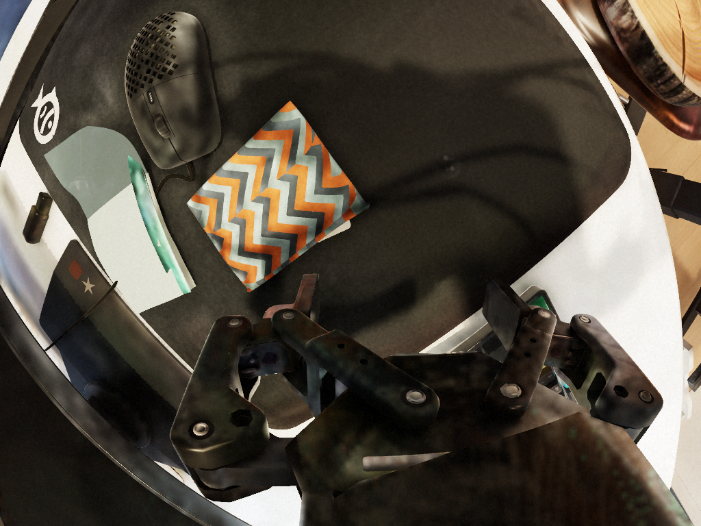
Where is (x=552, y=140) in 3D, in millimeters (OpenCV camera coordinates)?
(136, -83, 177)

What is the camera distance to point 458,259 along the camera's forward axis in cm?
21.0

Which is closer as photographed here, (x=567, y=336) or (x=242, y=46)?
(x=567, y=336)

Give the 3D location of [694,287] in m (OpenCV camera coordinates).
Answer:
(1.653, 0.117, 0.913)

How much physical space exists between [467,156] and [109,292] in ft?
1.003

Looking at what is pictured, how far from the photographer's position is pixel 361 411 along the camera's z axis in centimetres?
7.4

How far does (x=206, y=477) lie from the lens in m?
0.061

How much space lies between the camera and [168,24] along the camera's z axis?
0.146 m

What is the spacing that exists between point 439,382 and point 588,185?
0.650 ft

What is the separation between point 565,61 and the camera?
15.7 centimetres

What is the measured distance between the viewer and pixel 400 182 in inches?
7.74

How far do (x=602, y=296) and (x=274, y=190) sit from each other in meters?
0.268

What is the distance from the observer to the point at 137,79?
0.149m

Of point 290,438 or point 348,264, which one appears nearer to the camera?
point 290,438

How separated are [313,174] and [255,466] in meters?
0.158

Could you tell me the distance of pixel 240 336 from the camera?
9.9cm

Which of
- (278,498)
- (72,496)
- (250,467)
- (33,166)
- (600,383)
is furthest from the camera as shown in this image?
(278,498)
